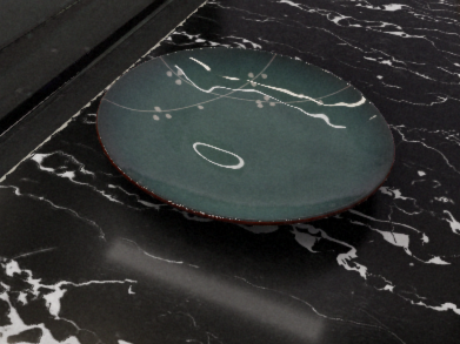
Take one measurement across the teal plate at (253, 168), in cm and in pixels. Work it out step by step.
Actual size ≈ 21.1 cm
Edge pixels: (97, 136), (392, 136)
Apparent size = 392 - 97 = 295 px
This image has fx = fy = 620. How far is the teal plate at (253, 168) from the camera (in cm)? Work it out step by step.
Depth = focal length · actual size / apparent size = 620 · 21.1 / 295 = 44.3 cm
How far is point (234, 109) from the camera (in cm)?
48.7
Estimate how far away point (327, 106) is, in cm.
49.1
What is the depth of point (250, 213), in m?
0.390
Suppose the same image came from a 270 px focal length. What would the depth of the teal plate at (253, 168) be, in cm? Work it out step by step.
Depth = focal length · actual size / apparent size = 270 · 21.1 / 295 = 19.3 cm
